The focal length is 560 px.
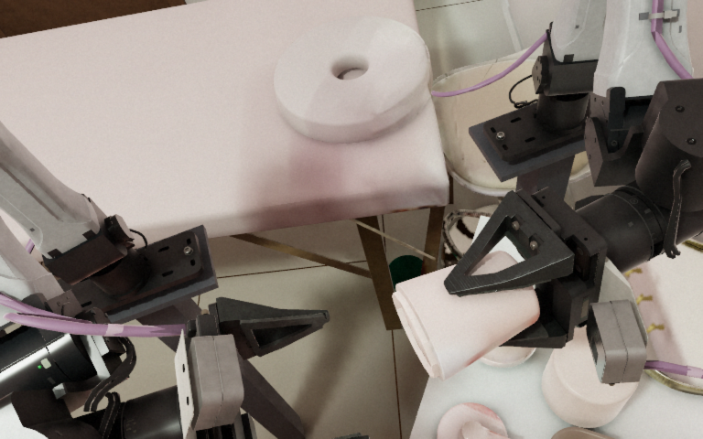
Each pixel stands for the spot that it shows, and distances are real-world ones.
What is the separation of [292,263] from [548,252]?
1461 millimetres

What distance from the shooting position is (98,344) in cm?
37.9

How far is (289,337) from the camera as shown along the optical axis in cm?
42.5

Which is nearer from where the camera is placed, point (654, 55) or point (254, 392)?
point (654, 55)

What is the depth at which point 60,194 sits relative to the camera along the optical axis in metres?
0.558

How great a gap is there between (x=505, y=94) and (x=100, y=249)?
0.894 meters

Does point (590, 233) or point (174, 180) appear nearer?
point (590, 233)

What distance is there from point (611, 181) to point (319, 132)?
0.635 metres

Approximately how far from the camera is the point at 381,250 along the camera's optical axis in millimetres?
1230

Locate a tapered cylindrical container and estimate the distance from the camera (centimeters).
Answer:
(459, 326), 37.2 centimeters

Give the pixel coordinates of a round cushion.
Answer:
(398, 59)

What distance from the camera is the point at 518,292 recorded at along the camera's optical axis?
0.382m

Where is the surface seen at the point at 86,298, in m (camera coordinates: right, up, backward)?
(-0.343, -0.102, -0.721)

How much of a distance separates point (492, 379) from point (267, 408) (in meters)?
0.709

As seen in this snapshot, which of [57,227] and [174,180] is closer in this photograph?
[57,227]

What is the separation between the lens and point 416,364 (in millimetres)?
1532

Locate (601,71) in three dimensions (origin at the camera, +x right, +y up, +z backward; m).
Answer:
(0.202, 0.119, -0.450)

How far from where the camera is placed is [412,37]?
42.45 inches

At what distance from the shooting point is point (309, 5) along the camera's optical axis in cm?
127.6
